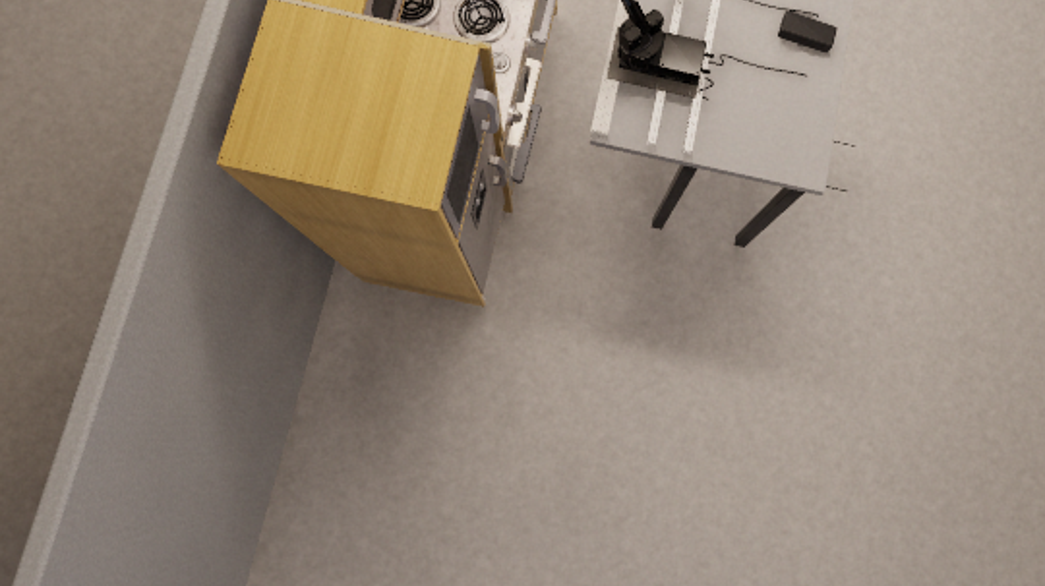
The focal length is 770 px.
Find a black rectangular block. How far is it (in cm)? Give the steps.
Location: (813, 35)
Edge pixels: (781, 23), (833, 40)
Size in the image = sqrt((833 - 781)**2 + (40 - 23)**2) = 55 px
Actual size ~ 13.2 cm
Distance from the camera = focal length * actual size / size in the image = 770 * 13.2 / 55 = 184.8 cm
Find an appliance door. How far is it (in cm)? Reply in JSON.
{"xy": [457, 190], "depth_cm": 145.9}
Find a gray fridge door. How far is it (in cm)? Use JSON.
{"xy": [471, 242], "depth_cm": 178.2}
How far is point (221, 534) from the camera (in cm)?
186.3
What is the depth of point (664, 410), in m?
2.34
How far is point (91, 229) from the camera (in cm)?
227.6
